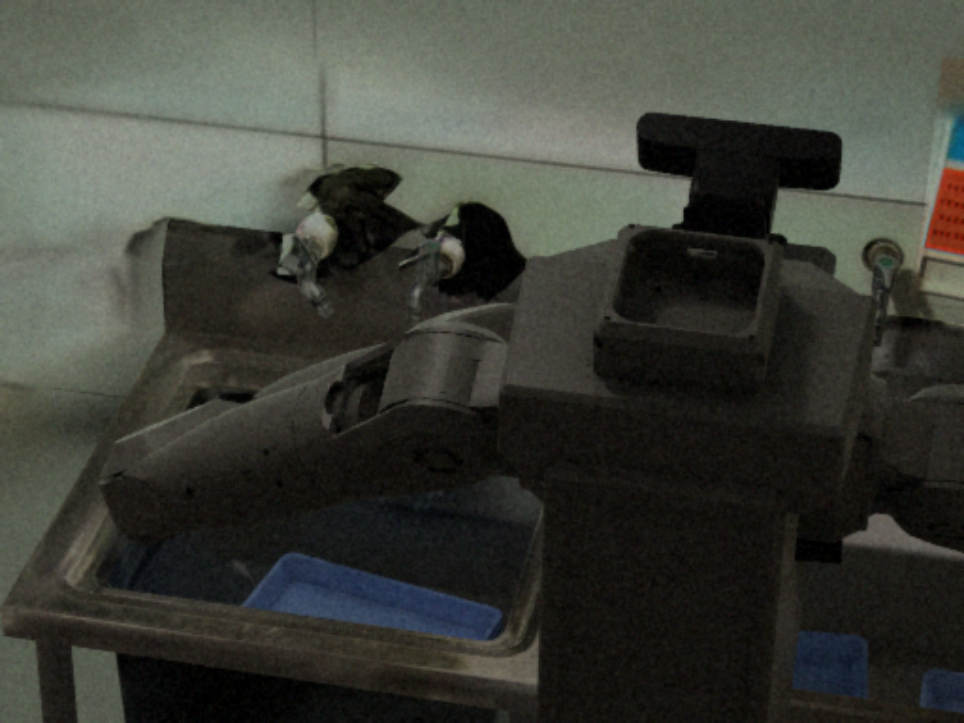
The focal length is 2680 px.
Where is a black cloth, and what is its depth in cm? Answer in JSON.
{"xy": [364, 217], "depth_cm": 308.8}
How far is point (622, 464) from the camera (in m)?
2.012
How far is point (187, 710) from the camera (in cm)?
292.5
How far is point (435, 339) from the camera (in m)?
2.274
